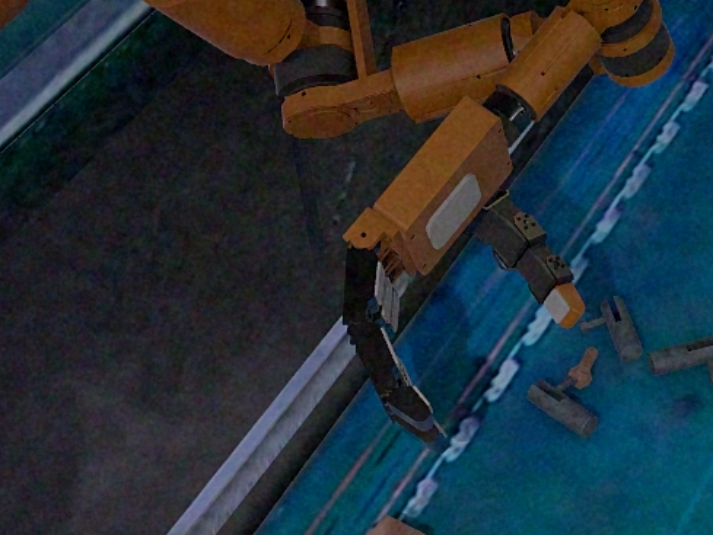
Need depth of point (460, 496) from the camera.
Approx. 4.7ft.
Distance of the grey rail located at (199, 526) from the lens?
Approx. 4.7ft.
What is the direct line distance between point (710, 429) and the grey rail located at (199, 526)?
Approx. 1.5ft.
